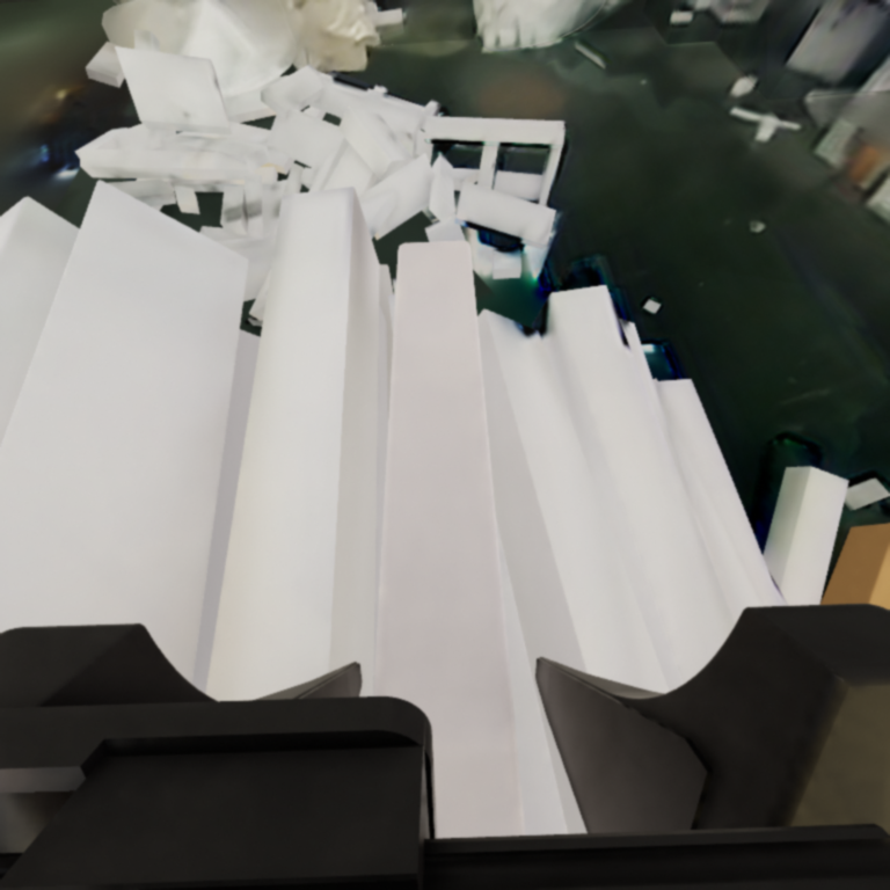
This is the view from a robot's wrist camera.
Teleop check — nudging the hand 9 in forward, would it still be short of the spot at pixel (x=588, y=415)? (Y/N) N.
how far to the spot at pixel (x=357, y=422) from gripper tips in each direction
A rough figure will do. 2 in left, 3 in up, 4 in forward.
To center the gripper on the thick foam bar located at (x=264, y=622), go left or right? Left.
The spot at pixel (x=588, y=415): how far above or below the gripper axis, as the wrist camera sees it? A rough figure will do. 3 in up.
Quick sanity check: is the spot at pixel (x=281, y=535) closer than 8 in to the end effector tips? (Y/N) Y.
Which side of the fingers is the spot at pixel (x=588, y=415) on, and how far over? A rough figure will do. 5 in right.
